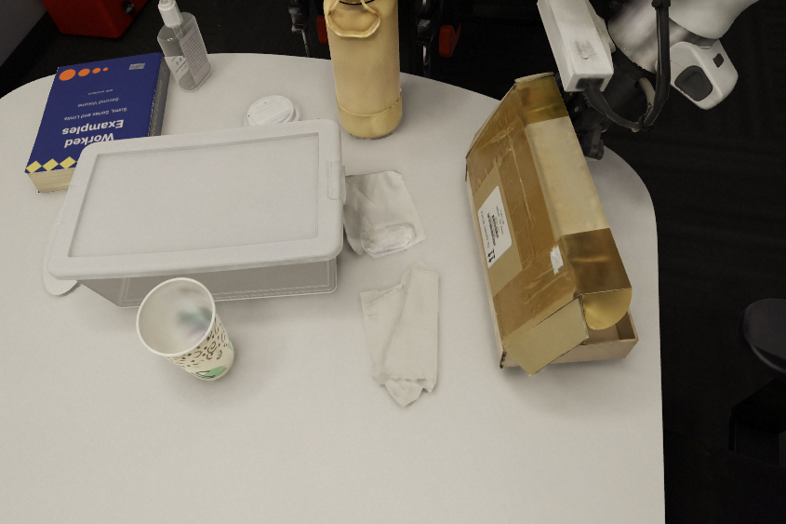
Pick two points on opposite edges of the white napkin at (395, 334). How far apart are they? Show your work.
Physical size ≈ 8.1 cm
Edge pixels: (366, 334), (436, 334)
Size in the image = 436 - 366 = 70 px
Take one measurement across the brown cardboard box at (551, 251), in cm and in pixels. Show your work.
Physical size ≈ 29.9 cm
Edge pixels: (520, 78), (572, 362)
Size in the image = √((572 - 520)² + (362 - 78)²) = 289 px
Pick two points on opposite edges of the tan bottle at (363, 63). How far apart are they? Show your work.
Physical size ≈ 8.9 cm
Edge pixels: (332, 65), (399, 62)
Size in the image = √((399 - 332)² + (65 - 62)²) = 67 px
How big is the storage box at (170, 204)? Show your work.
Physical size ≈ 33.9 cm
Edge pixels: (59, 216), (345, 187)
Size in the image = √((345 - 59)² + (216 - 187)²) = 287 px
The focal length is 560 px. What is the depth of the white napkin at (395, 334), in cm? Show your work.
Distance = focal length × physical size / size in the image = 560 × 8.1 / 70 = 64.8 cm
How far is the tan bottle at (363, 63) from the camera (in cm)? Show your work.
Distance = focal length × physical size / size in the image = 560 × 8.9 / 67 = 74.4 cm
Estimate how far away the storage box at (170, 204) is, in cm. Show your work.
Distance = focal length × physical size / size in the image = 560 × 33.9 / 287 = 66.1 cm
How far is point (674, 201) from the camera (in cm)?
153.3
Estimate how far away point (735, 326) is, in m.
1.33
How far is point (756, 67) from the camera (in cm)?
174.0
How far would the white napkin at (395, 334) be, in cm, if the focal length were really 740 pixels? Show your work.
Distance = focal length × physical size / size in the image = 740 × 8.1 / 70 = 85.6 cm
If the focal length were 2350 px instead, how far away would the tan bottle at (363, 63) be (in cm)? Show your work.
Distance = focal length × physical size / size in the image = 2350 × 8.9 / 67 = 312.2 cm
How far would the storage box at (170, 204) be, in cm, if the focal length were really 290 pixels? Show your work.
Distance = focal length × physical size / size in the image = 290 × 33.9 / 287 = 34.3 cm
